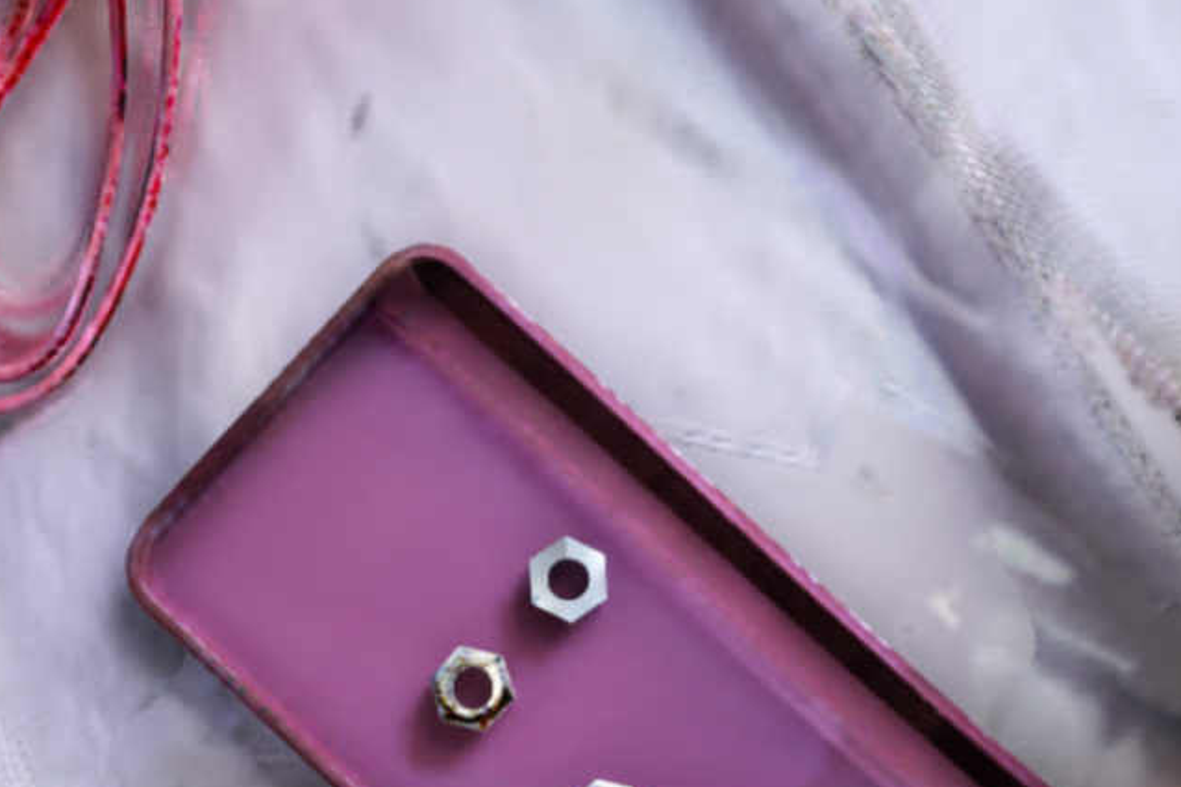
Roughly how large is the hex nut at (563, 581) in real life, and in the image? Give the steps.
Actual size ~ 1.4 cm
Opposite edges: (533, 602), (603, 556)
Apparent size = sqrt((603 - 533)**2 + (602 - 556)**2) = 84 px
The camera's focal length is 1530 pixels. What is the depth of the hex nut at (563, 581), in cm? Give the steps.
Depth = focal length * actual size / apparent size = 1530 * 1.4 / 84 = 25.5 cm
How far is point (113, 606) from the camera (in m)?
0.27
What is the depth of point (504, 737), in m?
0.27
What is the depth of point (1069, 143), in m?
0.28
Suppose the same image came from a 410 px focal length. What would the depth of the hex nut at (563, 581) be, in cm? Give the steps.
Depth = focal length * actual size / apparent size = 410 * 1.4 / 84 = 6.8 cm
